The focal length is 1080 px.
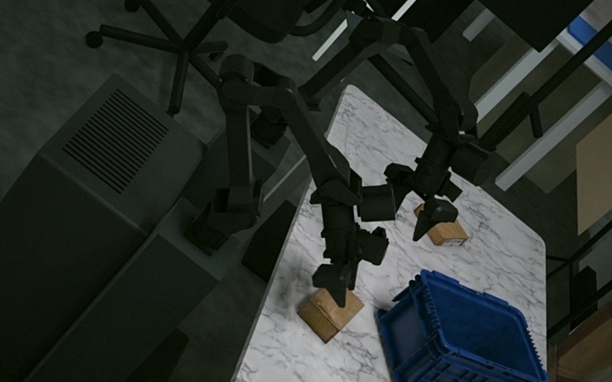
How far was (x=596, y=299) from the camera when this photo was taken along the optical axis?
350.3 centimetres

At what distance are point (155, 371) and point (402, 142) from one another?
0.85 m

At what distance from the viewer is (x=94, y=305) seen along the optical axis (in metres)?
2.01

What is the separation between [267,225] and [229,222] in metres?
1.60

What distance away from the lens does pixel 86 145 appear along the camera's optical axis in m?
2.09

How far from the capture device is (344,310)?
2.03 metres

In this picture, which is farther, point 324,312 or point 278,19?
point 278,19

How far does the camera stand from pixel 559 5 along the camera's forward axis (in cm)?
292.5

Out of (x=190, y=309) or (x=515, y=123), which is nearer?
(x=190, y=309)

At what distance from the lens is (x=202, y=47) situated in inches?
149.37

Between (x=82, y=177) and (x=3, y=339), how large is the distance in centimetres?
44.4

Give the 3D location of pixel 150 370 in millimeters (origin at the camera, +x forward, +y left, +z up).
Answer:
(2547, 367, -424)

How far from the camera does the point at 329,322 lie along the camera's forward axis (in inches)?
77.85

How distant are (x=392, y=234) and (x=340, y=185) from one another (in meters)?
0.62

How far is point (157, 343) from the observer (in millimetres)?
2022

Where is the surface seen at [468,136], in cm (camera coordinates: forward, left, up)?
(203.5, -30.7, 10.3)

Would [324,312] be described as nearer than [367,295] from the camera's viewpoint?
Yes

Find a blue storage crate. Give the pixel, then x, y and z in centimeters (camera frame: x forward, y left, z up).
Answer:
(449,331), at (222.9, -29.7, -29.0)
